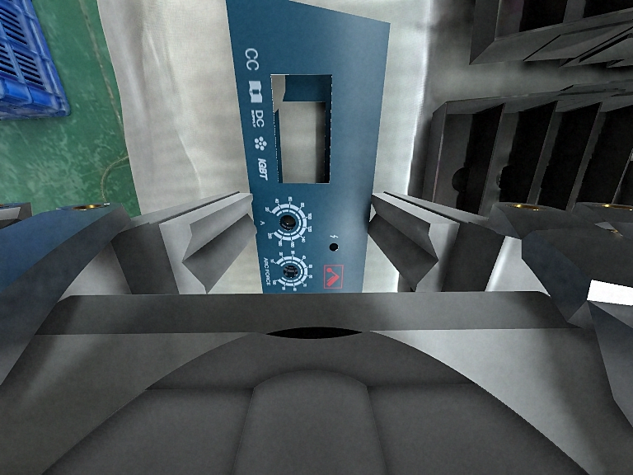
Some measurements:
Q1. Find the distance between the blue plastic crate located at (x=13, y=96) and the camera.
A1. 61.5 centimetres

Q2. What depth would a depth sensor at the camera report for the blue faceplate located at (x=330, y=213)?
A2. 10.1 centimetres

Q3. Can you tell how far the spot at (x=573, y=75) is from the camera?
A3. 11.7 centimetres

